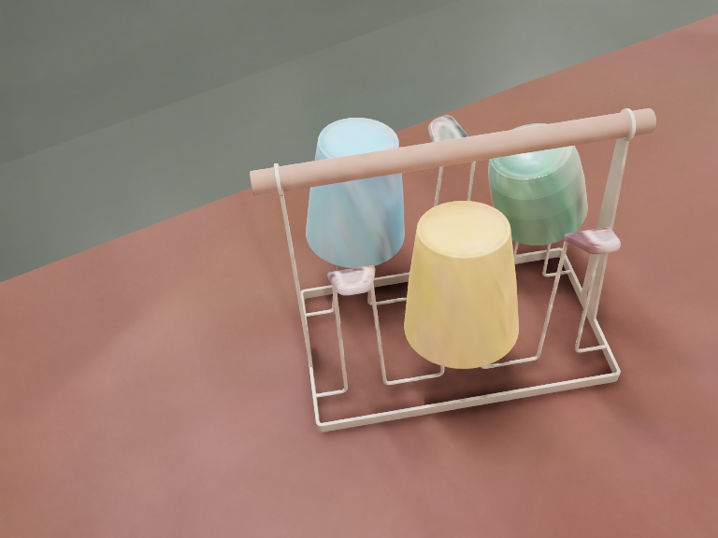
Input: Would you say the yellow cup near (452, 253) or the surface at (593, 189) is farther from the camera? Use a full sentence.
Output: Of the yellow cup near (452, 253) and the surface at (593, 189), the camera is farther from the surface at (593, 189).
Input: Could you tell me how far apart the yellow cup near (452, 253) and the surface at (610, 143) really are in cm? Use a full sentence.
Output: Going straight from the yellow cup near (452, 253) to the surface at (610, 143) covers 36.6 centimetres.
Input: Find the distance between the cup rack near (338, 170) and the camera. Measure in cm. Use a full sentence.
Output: The cup rack near (338, 170) sits 40.0 centimetres from the camera.
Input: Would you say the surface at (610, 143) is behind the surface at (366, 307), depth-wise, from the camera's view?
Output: Yes.
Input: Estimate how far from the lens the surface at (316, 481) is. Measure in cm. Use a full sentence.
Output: From where the picture was taken, the surface at (316, 481) is about 48.2 centimetres away.
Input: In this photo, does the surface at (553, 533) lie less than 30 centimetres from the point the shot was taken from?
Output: No.
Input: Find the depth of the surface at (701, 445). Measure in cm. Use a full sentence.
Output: From the viewpoint of this photo, the surface at (701, 445) is 47.9 centimetres away.
